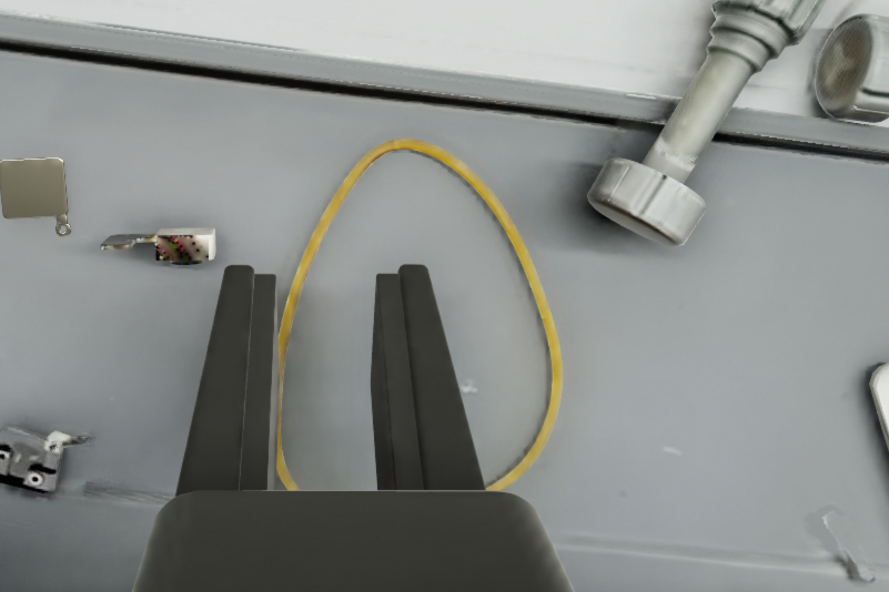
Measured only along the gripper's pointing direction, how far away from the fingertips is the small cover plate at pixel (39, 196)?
Moving straight along its axis, the tool tip reaches the level of the small cover plate at pixel (39, 196) after 1.4 inches.
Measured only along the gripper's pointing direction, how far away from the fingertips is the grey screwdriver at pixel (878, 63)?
Moving straight along its axis, the tool tip reaches the level of the grey screwdriver at pixel (878, 63) after 1.5 inches.
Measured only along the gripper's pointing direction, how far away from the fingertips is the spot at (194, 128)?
Moving straight along its axis, the tool tip reaches the level of the spot at (194, 128) after 1.7 inches.
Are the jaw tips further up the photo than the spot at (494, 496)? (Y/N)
Y.
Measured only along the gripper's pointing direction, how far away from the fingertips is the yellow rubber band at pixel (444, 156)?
Moving straight along its axis, the tool tip reaches the level of the yellow rubber band at pixel (444, 156) after 1.6 inches.
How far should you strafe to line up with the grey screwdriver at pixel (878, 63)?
For the fingers to line up with the grey screwdriver at pixel (878, 63), the hand should shift 3.6 inches to the right.
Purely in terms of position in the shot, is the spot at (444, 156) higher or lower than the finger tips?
In the shot, the spot at (444, 156) appears higher than the finger tips.
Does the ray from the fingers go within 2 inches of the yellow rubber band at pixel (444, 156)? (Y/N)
Y
